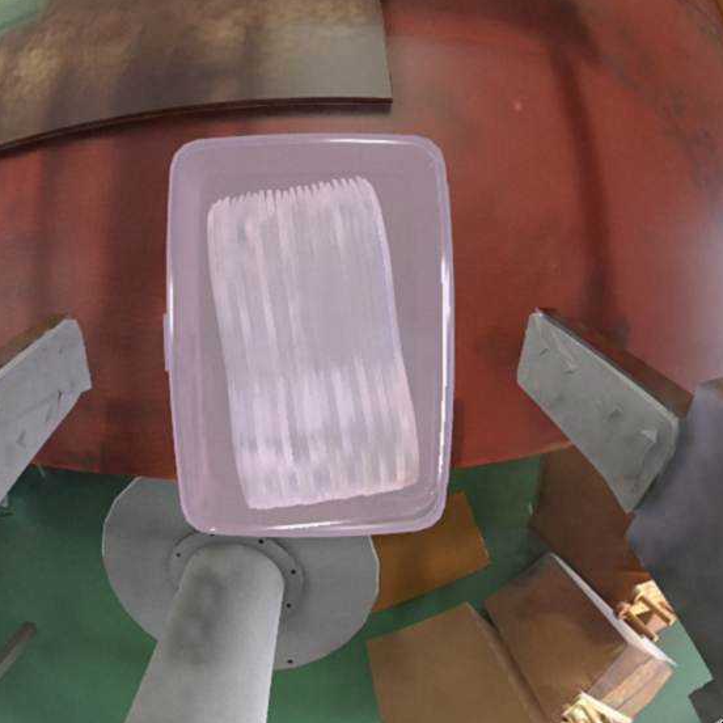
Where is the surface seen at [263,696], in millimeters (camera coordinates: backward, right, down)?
(-380, -102, 429)

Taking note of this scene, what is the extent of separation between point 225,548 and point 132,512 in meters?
0.18

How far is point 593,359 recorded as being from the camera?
55mm

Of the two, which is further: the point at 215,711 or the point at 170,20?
the point at 215,711

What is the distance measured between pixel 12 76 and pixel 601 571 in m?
1.15

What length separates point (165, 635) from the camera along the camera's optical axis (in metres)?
0.42

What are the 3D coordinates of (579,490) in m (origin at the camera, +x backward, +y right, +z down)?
(-0.907, 0.562, 0.342)

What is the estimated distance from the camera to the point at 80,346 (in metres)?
0.06

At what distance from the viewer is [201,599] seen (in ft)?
1.60

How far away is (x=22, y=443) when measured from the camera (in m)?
0.04

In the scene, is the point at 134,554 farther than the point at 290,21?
Yes

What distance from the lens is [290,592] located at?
0.67 meters

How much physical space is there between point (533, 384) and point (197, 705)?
479mm

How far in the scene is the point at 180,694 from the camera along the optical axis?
30.9cm

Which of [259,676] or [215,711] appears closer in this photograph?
[215,711]

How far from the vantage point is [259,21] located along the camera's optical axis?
0.279 feet

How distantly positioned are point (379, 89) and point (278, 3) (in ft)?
0.15
